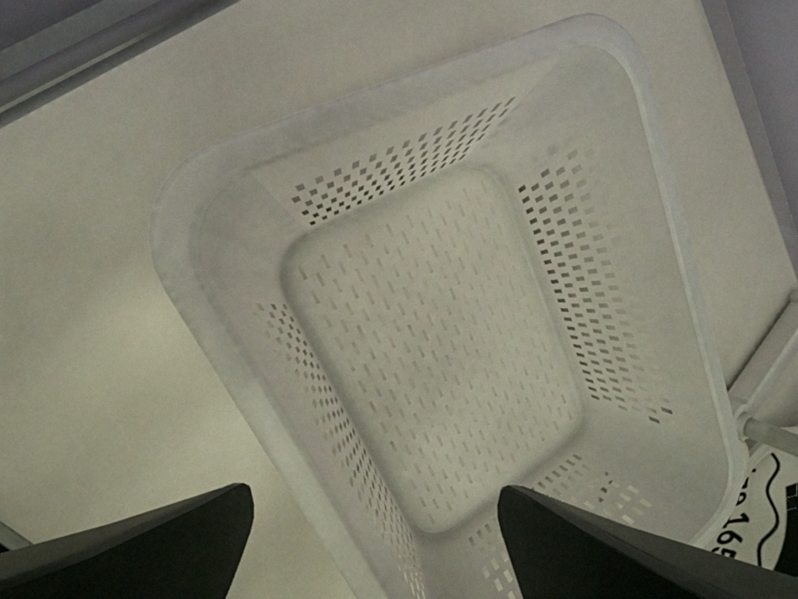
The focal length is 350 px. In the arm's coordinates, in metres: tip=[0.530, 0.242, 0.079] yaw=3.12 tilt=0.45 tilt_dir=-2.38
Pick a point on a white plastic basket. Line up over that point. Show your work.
White plastic basket: pixel (203, 216)
Going straight down, the gripper lands at: (314, 342)
Error right in the image: about -0.050 m
Error up in the image: about 0.072 m
Image right, in the arm's axes = (cos(yaw), sin(yaw)) = (cos(3.12), sin(3.12)) = (-1.000, 0.022)
Image up, in the arm's axes = (-sin(yaw), cos(yaw)) = (-0.022, -1.000)
Move = error right * image right + error up * image up = -0.050 * (-1.000, 0.022) + 0.072 * (-0.022, -1.000) = (0.048, -0.073) m
New position = tip + move = (0.530, 0.242) + (0.048, -0.073) = (0.578, 0.169) m
Length of the move = sqrt(0.048^2 + (-0.073)^2) = 0.087 m
Lined up already (within 0.02 m)? 0.087 >= 0.02, so no
